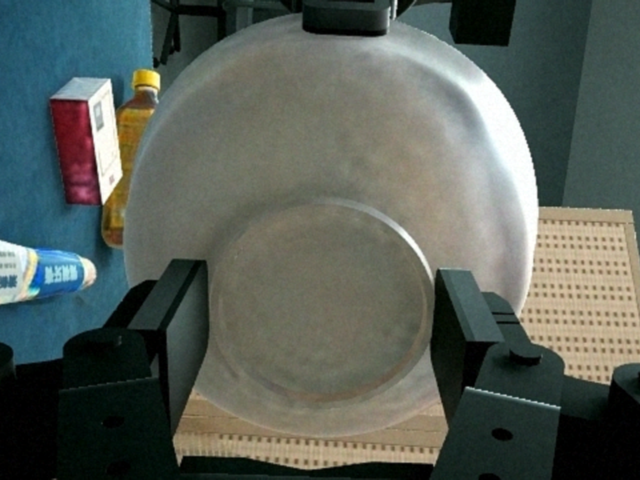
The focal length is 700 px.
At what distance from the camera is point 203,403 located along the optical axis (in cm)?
143.9

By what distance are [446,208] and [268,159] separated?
0.133ft

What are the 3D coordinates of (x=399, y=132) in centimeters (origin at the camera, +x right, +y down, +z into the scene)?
(1.7, -2.4, 15.4)

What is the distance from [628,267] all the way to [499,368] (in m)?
1.625

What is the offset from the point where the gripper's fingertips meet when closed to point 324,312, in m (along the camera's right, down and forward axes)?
(0.001, 0.001, 0.006)

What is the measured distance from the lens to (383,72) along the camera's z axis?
161mm

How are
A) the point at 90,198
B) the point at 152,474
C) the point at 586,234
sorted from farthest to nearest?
1. the point at 586,234
2. the point at 90,198
3. the point at 152,474

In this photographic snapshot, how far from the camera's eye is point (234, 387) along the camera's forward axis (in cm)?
17.0

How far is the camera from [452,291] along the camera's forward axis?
137 mm

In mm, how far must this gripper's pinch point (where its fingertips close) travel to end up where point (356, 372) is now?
21

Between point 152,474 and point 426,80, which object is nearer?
point 152,474

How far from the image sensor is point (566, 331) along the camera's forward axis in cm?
151.3

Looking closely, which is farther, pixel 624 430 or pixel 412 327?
pixel 412 327

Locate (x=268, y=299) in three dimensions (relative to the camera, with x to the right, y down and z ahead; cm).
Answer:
(-1.1, 1.3, 15.7)

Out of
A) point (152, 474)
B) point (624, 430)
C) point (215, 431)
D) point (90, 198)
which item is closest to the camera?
point (152, 474)

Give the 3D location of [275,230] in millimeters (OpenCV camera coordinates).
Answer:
(-10, -2, 152)

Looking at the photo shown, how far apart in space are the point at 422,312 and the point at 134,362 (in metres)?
0.072

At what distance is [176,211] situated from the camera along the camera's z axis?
16.0 cm

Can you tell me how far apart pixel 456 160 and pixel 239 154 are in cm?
4.9

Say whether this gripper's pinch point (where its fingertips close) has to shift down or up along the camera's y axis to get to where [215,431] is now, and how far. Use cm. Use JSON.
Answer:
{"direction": "down", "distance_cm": 36.6}

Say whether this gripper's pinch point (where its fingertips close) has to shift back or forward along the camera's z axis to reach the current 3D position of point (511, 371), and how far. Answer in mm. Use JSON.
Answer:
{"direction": "back", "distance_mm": 47}

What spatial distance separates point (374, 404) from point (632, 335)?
1.506m

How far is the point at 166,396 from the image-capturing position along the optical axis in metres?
0.122

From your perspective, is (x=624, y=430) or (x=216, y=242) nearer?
(x=624, y=430)

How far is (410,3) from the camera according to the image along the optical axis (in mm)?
295

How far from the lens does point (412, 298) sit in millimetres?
156

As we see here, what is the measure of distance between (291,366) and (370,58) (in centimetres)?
7.4
